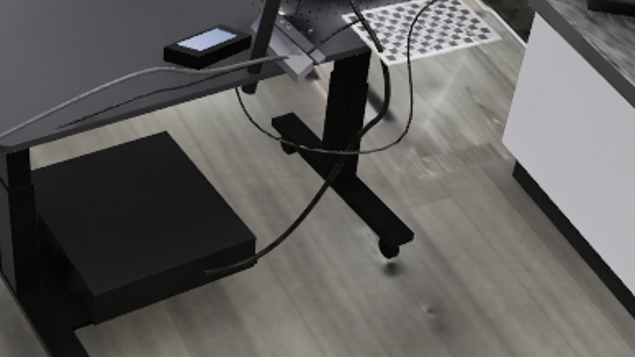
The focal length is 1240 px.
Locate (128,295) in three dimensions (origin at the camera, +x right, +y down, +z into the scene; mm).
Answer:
(-424, 263, 2794)

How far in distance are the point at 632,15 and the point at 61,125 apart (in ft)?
3.72

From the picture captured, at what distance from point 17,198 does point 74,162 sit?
410 mm

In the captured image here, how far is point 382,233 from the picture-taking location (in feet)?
10.28

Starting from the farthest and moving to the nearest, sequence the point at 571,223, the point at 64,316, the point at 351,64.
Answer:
the point at 571,223 > the point at 351,64 > the point at 64,316

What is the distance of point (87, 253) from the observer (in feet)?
9.29

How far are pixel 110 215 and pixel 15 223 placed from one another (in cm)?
28.1

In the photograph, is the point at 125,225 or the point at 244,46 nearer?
the point at 244,46

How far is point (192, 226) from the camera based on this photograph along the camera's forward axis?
9.625 ft

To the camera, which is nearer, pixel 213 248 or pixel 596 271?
pixel 213 248

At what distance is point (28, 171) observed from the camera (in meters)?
2.65

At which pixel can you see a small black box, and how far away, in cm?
(624, 5), 242.7 cm

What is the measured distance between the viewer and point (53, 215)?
2.92m

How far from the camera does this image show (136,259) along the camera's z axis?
9.285 ft

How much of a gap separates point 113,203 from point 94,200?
0.05 meters

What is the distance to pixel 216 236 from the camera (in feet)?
9.56

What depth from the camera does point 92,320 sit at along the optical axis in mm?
2787

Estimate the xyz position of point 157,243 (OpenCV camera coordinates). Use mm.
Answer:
(-369, 150, 2879)
